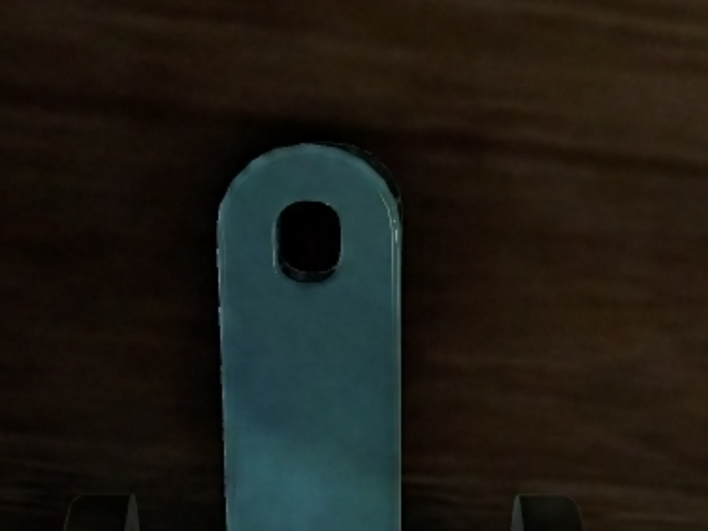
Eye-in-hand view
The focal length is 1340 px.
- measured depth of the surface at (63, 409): 17.8 cm.
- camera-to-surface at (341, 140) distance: 15.1 cm.
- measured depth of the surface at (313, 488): 16.4 cm.
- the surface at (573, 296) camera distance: 16.9 cm.
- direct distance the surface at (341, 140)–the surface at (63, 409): 5.7 cm.
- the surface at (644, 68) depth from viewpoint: 14.7 cm.
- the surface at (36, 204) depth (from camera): 15.5 cm.
